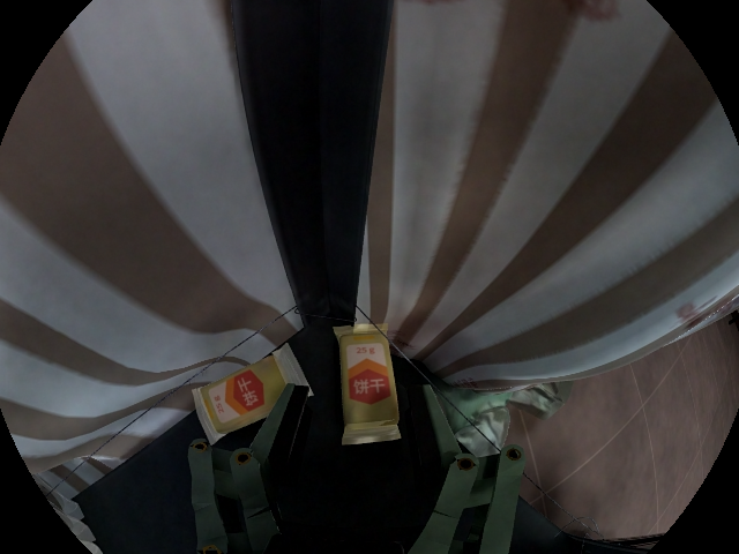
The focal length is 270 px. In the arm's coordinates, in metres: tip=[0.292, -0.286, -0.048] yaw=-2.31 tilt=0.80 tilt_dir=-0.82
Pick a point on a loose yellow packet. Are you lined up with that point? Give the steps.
Loose yellow packet: pixel (378, 424)
Spot straight below the gripper: (355, 403)
Gap right in the picture ≈ 0.014 m
Gap up in the picture ≈ -0.014 m
Picture right, in the arm's axes = (cos(yaw), sin(yaw)) = (cos(-2.31), sin(-2.31)) = (-0.674, -0.739)
Picture up, in the arm's axes = (-sin(yaw), cos(yaw)) = (0.739, -0.674)
Move = gap right × picture right + gap up × picture up = 0.014 × (-0.674, -0.739) + (-0.014) × (0.739, -0.674) = (-0.020, -0.001) m
Goal = tip + move = (0.292, -0.286) + (-0.020, -0.001) = (0.272, -0.287) m
Distance to move = √((-0.020)² + (-0.001)²) = 0.02002 m
Lined up (within 0.02 m)? 0.02002 ≥ 0.02, so no
